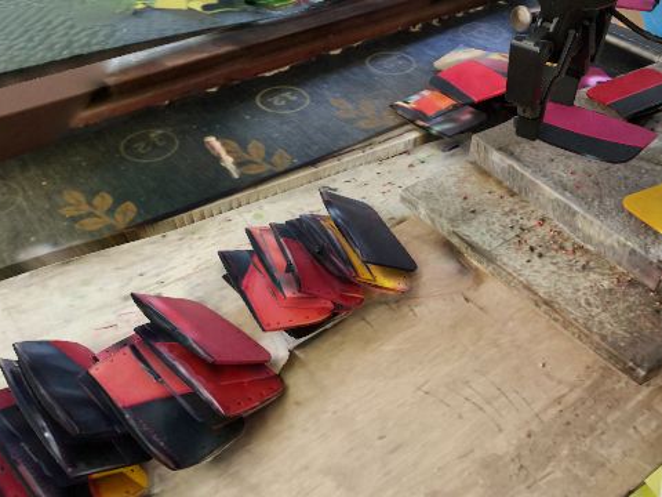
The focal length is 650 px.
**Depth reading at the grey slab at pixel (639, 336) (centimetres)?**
53.7

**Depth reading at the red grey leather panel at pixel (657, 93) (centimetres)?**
76.6

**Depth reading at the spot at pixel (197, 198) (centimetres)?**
71.2

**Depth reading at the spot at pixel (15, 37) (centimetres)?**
89.7

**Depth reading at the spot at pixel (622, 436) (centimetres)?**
48.4

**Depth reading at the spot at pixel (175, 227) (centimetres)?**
69.4

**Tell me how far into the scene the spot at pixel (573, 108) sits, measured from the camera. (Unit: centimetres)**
63.4

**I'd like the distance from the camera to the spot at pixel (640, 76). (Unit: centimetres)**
80.0

